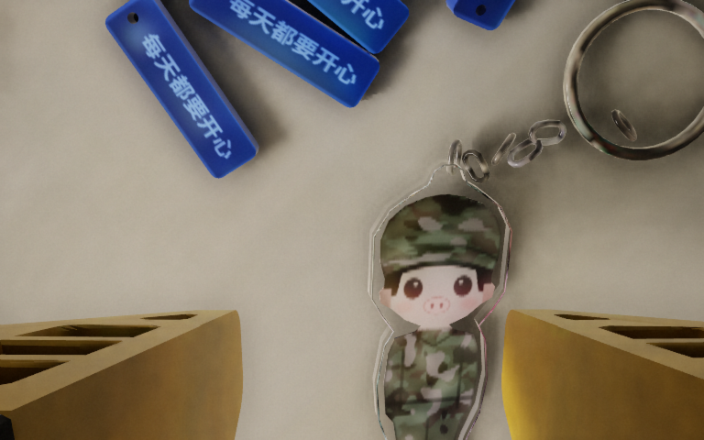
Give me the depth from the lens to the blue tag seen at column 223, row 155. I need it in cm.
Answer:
11.3
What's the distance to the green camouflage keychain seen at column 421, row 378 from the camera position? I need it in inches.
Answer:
4.9
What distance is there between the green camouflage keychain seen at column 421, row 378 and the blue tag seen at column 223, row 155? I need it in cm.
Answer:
5.1
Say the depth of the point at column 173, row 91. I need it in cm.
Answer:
11.0
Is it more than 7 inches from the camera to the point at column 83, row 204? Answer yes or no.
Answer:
No.
